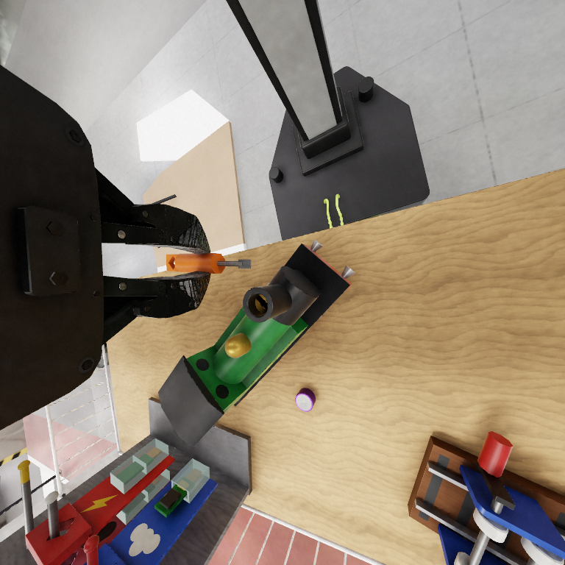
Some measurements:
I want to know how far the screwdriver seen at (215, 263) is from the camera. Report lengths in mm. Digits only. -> 183
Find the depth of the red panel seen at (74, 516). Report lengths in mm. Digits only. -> 162
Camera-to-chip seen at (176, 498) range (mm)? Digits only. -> 170
